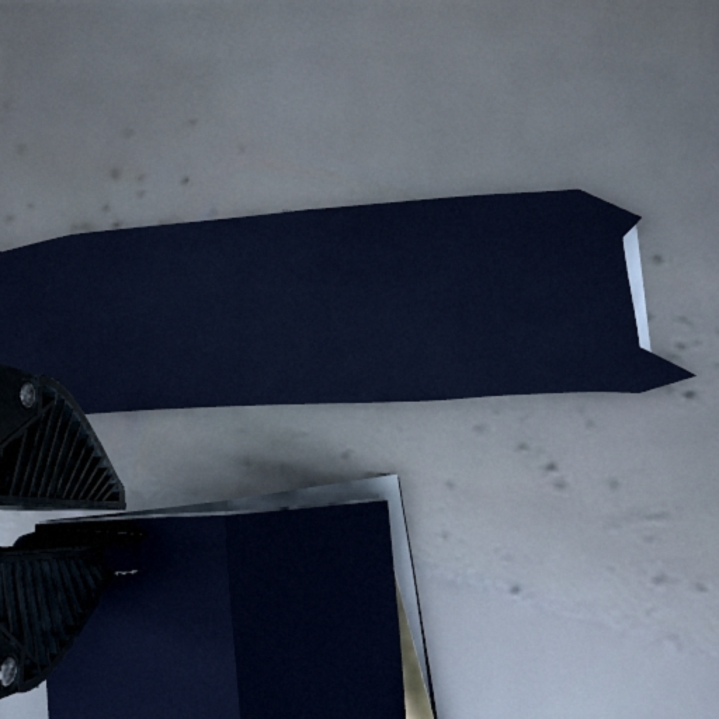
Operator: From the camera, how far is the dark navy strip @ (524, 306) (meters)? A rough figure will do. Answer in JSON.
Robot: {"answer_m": 0.23}
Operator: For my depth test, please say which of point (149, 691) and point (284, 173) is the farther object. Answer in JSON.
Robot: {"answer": "point (284, 173)"}
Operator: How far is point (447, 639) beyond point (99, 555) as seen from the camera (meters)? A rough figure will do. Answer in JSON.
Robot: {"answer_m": 0.04}
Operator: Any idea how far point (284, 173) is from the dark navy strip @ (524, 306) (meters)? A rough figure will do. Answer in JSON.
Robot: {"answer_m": 0.08}
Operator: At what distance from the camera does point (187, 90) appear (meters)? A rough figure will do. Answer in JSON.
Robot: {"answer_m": 0.26}
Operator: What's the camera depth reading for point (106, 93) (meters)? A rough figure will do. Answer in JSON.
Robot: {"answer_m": 0.26}
